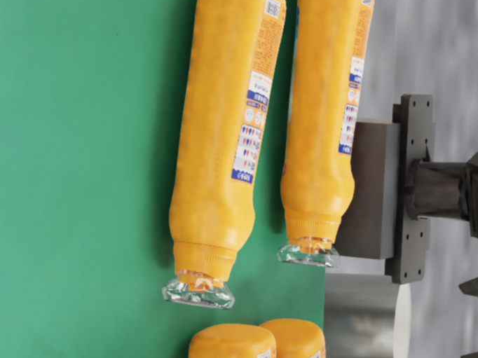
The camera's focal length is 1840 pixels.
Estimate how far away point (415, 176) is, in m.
1.923
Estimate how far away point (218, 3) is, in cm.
164.2
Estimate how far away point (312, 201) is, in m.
1.814
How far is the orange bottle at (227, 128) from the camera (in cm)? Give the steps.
Physical size ≈ 7.8 cm
Edges: (181, 122), (263, 133)
Size in pixels = √((263 - 181)² + (133 - 122)²) = 83 px
Distance from the camera = focal length × physical size / size in pixels = 1840 × 7.8 / 83 = 172.9 cm
